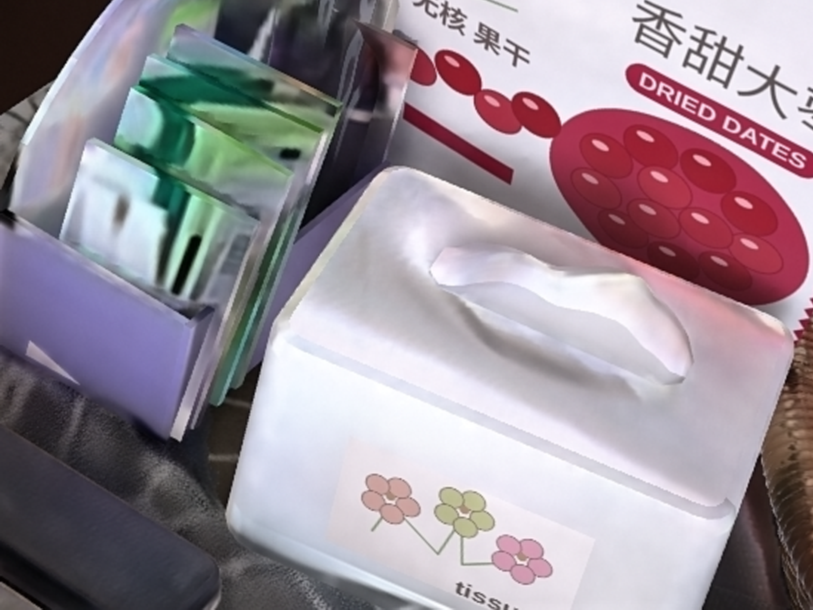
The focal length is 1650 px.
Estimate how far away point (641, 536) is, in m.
0.481
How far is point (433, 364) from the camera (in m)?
0.494
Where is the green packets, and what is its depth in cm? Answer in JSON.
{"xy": [181, 162], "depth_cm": 53.9}
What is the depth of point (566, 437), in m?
0.484
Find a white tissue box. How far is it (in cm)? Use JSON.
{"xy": [474, 329], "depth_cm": 51.2}
